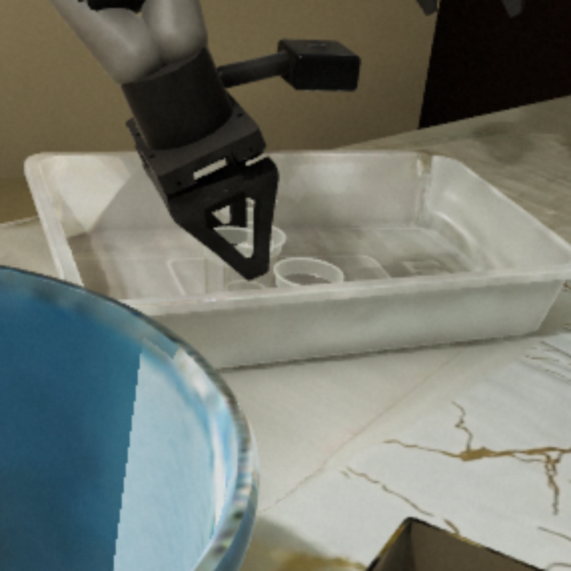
How far would I have to move to get from the surface at column 152, row 502 to the surface at column 380, row 342 in a straight line (meters)? Tell me briefly. Around 0.36 m, point to point.
How far would I have to move to get from the surface at column 388, row 244 to the surface at column 156, row 98 in a straight line (meters)? Tell me briefly. Around 0.34 m, point to point.
How far would I have to move to get from the surface at column 114, row 176 to the surface at column 282, row 296 in a straight line (meters)? Tell me briefly. Around 0.25 m, point to point.
How far away does the surface at column 186, row 148 sit from the point where this was shot (meters)? Tell me briefly. Somewhere near 0.66 m.
Tell me how far into the scene the surface at column 282, row 296 sits, measured from the camera. Use meters. Tell me briefly. Close to 0.70 m.
